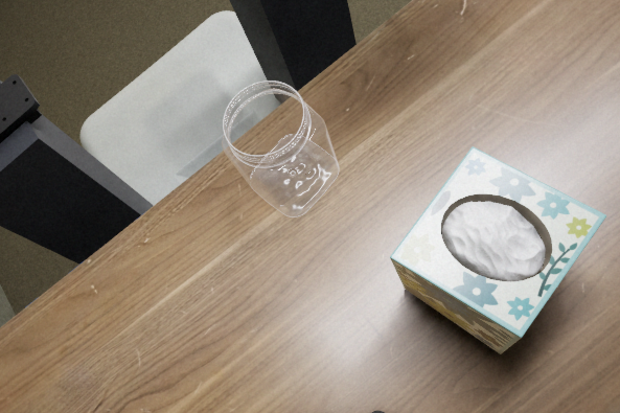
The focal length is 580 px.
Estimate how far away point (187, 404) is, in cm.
59.9
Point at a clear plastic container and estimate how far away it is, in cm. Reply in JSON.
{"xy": [266, 133], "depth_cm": 63.3}
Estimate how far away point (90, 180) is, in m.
0.891
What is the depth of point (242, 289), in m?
0.620
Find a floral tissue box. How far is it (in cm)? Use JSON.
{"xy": [566, 223], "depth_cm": 42.6}
